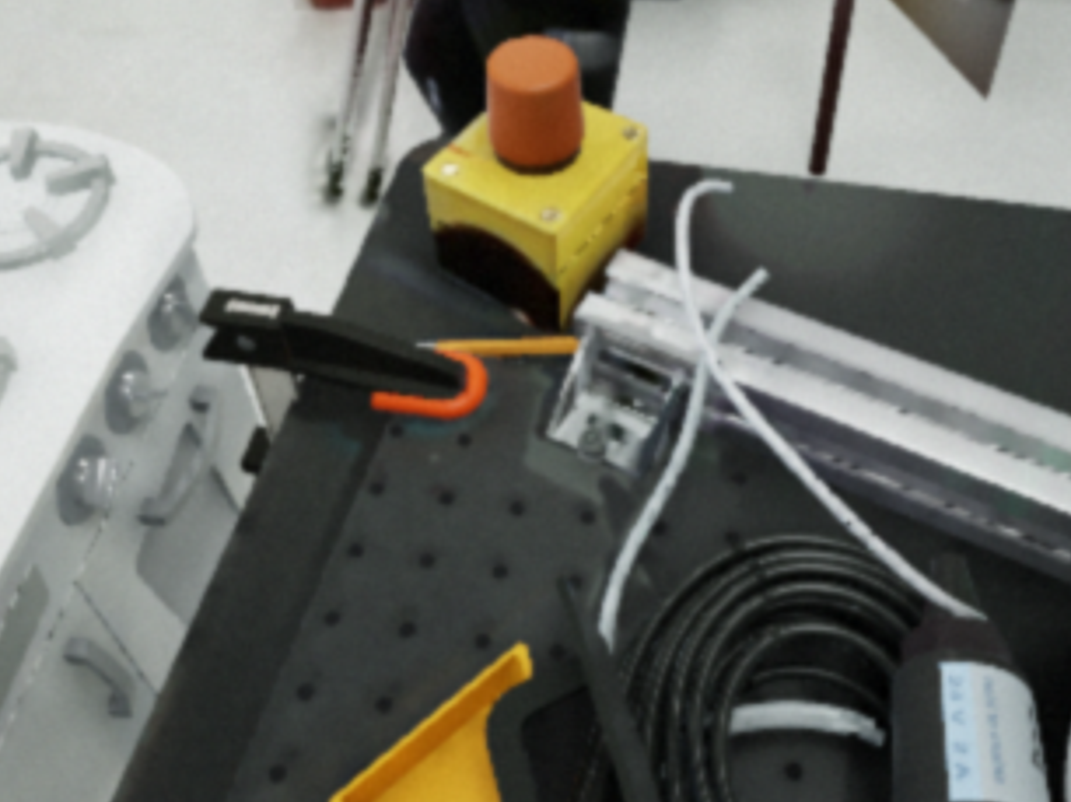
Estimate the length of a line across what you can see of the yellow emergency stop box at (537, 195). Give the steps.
Physical size ≈ 9.5 cm
Edges: (477, 297), (591, 105)
Apparent size = sqrt((591 - 477)^2 + (297 - 105)^2) = 223 px
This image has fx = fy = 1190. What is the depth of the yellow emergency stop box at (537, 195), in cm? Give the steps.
Distance from the camera = focal length * physical size / apparent size = 1190 * 9.5 / 223 = 50.7 cm
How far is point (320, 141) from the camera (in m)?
1.631
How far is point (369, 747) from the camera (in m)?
0.369
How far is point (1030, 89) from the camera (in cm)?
172.8
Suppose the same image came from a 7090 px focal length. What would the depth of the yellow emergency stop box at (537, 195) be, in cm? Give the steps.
Distance from the camera = focal length * physical size / apparent size = 7090 * 9.5 / 223 = 302.0 cm
